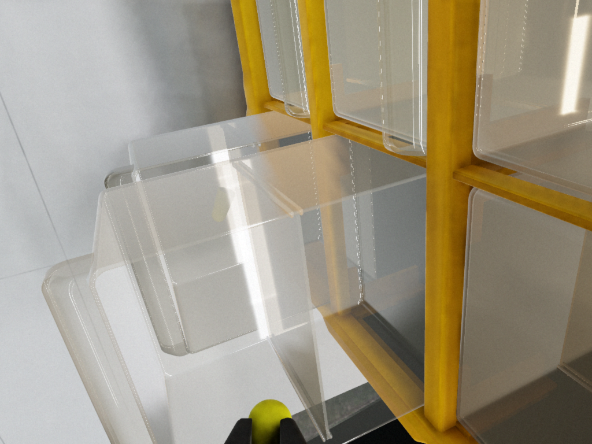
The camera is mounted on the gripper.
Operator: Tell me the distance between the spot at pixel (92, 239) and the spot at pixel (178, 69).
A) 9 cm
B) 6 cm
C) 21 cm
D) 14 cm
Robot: D)
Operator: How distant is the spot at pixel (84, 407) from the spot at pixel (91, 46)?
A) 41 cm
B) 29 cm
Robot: B)
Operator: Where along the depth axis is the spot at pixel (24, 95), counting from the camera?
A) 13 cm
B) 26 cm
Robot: B)
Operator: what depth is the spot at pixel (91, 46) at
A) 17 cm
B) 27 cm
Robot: B)
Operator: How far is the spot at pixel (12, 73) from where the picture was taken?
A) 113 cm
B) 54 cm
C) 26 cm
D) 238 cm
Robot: C)
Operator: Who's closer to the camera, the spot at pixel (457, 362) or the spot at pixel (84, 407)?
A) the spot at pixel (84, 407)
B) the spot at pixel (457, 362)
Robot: B)
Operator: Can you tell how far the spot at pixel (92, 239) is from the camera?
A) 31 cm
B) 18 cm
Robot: A)
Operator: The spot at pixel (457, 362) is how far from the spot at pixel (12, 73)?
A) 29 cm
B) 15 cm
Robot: A)
